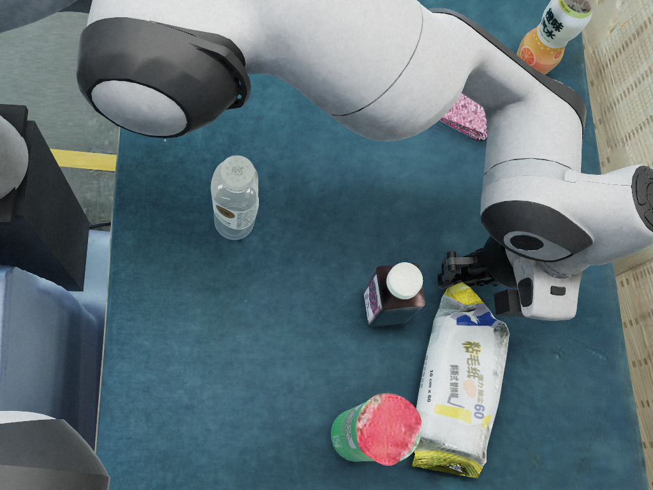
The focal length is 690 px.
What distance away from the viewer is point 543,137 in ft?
2.22

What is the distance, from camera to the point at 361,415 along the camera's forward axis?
2.318 ft

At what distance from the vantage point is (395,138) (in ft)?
1.83

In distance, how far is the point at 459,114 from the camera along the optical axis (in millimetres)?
1049

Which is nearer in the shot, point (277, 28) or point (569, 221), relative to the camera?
point (277, 28)

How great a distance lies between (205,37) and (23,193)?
0.58 metres

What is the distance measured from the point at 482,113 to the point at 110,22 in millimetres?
714

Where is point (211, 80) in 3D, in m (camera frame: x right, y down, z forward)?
(-0.078, -0.111, 0.468)

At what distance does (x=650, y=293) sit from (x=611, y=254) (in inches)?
20.32

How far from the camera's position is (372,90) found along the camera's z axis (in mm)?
504

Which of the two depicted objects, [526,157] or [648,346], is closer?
[526,157]

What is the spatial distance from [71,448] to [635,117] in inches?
41.64

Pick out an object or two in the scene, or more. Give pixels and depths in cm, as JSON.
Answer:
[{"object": "green chip can", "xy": [340, 431], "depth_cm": 81.9}, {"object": "dark purple grape juice bottle", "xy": [375, 304], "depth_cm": 86.3}, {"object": "clear bottle", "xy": [226, 208], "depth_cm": 82.8}]

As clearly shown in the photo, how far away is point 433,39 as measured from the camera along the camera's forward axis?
0.52 metres

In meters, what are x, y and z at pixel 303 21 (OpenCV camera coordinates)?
(-0.015, -0.149, 0.462)

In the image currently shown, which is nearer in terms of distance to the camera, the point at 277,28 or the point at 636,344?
the point at 277,28

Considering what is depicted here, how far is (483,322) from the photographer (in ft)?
3.04

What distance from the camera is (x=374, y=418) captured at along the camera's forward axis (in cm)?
70.6
